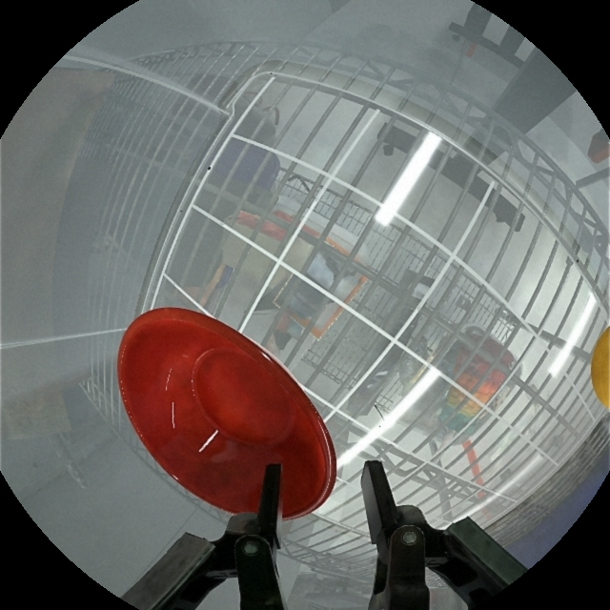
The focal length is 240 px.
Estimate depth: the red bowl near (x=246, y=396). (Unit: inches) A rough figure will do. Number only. 6
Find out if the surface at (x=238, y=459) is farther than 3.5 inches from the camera Yes.
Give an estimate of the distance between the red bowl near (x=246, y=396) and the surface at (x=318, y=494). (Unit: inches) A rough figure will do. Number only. 3
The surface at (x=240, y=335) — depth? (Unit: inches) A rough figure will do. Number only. 4
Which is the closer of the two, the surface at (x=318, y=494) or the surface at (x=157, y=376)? surface at (x=318, y=494)
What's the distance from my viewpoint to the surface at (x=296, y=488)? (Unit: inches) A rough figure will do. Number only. 5
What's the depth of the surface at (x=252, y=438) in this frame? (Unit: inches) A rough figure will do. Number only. 7
